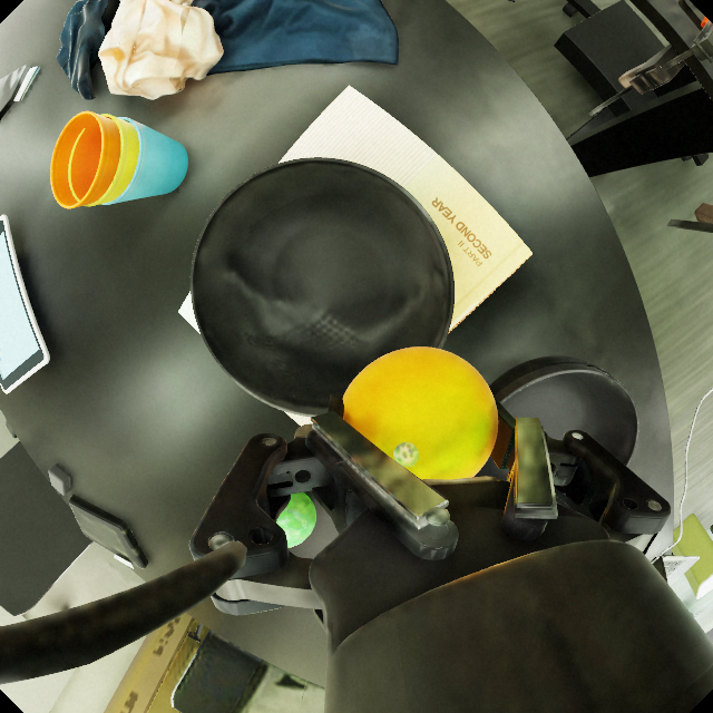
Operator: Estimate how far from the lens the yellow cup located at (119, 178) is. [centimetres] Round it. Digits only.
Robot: 18
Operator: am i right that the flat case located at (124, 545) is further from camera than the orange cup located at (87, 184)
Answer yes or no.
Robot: yes
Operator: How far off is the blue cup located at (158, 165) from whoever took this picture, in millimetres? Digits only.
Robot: 217
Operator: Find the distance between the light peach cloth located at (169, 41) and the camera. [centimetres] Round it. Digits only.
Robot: 17
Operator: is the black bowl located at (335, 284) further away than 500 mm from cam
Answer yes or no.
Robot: no
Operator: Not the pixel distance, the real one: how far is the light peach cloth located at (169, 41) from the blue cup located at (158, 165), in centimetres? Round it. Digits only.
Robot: 13
